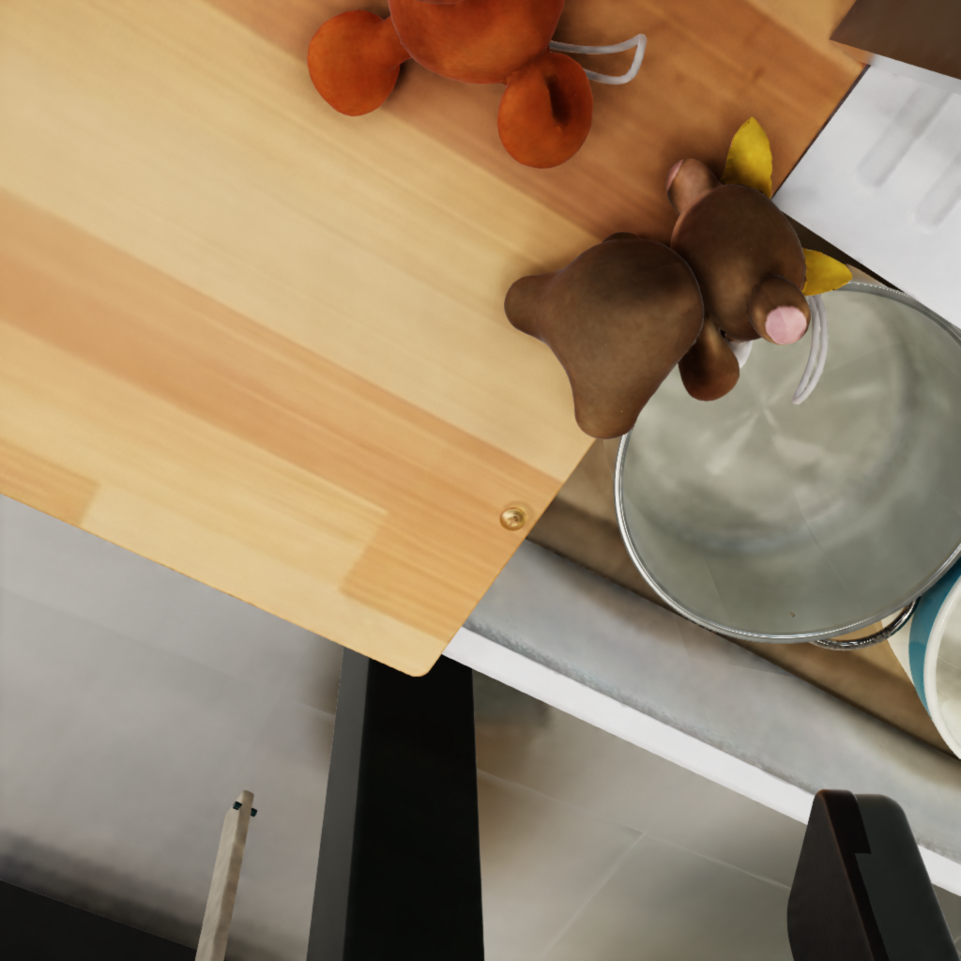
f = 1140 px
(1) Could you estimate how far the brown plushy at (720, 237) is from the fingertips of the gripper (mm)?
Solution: approx 155 millimetres
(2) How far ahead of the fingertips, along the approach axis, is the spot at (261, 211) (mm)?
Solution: 169 millimetres in the pointing direction.
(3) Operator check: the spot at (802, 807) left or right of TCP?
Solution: Right, as far as I can tell.
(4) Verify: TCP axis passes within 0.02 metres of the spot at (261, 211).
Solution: nope
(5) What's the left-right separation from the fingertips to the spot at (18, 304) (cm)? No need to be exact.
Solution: From here, 10 centimetres to the left.
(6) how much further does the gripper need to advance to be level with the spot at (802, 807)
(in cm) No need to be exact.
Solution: 17 centimetres or so.
